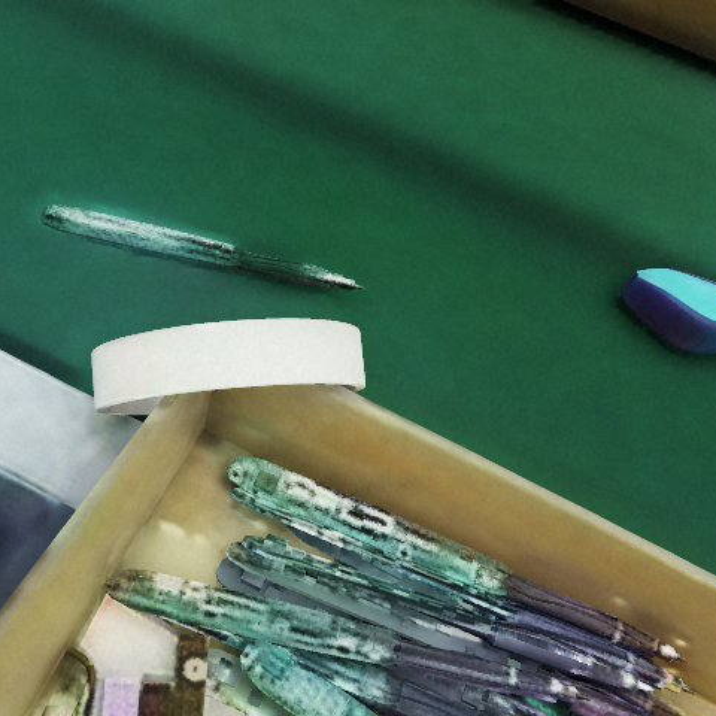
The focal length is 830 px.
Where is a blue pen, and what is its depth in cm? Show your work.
Pixel: (691, 306)
Edge pixels: (679, 270), (679, 351)
Size in the image = 351 - 270 = 81 px
Physical size: about 3.5 cm
Depth = focal length * physical size / size in the image = 830 * 3.5 / 81 = 35.9 cm
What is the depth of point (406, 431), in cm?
24.7
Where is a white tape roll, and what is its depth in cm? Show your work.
Pixel: (269, 348)
Edge pixels: (92, 377), (360, 348)
Size in the image = sqrt((360 - 92)^2 + (377 - 348)^2) = 270 px
Physical size: about 8.2 cm
Depth = focal length * physical size / size in the image = 830 * 8.2 / 270 = 25.2 cm
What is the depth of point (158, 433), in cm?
23.8
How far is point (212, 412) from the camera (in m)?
0.284
